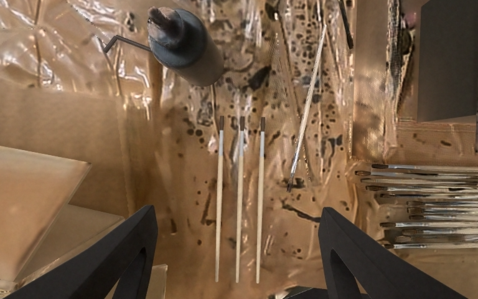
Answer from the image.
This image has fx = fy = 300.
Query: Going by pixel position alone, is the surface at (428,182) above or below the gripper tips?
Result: above
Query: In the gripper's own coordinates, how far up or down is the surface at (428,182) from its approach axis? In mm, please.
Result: 113 millimeters down
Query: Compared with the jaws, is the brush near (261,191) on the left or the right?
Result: right
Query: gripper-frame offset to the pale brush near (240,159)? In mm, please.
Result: 2 millimeters to the right / 92 millimeters down / 183 millimeters forward
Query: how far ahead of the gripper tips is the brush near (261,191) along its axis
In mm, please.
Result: 165 millimeters
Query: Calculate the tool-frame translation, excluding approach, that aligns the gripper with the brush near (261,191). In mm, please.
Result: 24 millimeters to the right / 122 millimeters down
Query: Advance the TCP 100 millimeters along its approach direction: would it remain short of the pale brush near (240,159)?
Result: yes
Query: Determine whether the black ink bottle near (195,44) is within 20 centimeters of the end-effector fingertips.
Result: yes
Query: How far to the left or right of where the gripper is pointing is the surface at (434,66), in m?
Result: 0.150 meters to the right
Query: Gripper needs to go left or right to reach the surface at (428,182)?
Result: right
